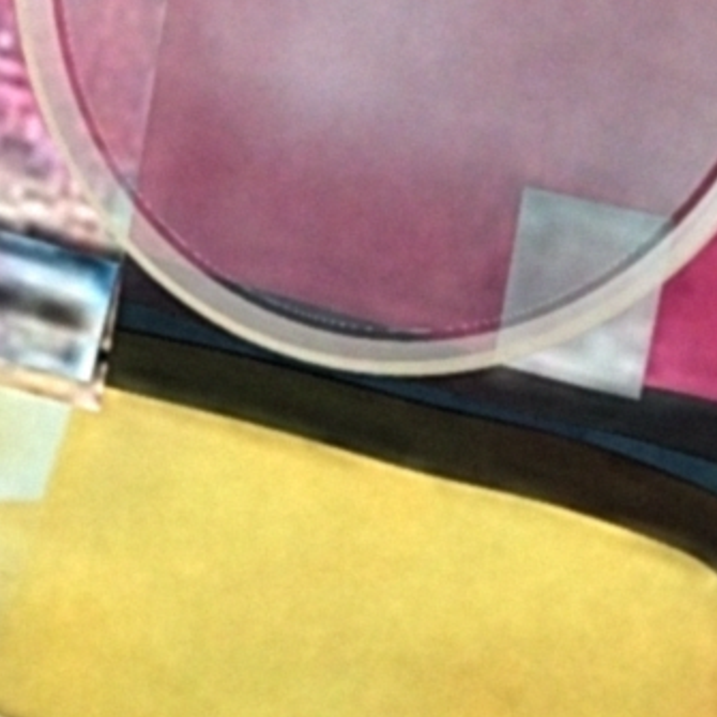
(1) What is the depth value of point 354,653?
Solution: 20.4 cm
(2) Using depth, how far is point 619,694 from point 146,544?
Solution: 7.4 cm
(3) Can you tell how far point 140,536 is from the camera?
Solution: 19.8 cm
(4) what is distance of point 619,694 to the camera
Solution: 20.9 cm
(5) Give the depth of point 24,692 relative to the camera.
Solution: 20.1 cm
(6) Point 31,578 to point 208,489, how far?
Solution: 2.9 cm
